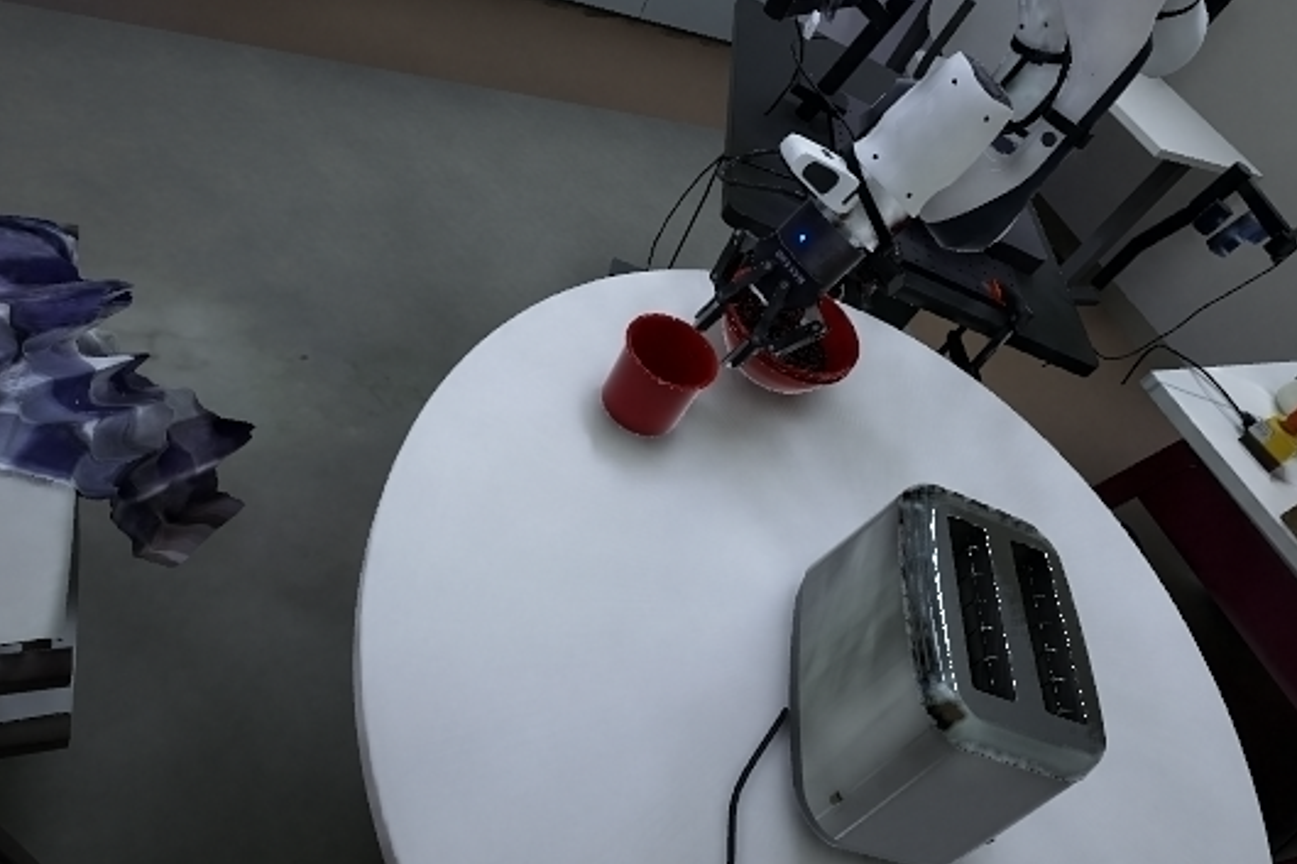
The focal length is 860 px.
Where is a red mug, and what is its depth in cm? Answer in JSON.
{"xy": [652, 392], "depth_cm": 76.4}
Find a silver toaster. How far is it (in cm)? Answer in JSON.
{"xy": [936, 730], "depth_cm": 53.7}
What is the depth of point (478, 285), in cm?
190.0
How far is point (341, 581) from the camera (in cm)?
134.2
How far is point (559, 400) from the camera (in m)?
0.788
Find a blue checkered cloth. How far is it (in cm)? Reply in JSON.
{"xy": [18, 409], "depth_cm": 71.4}
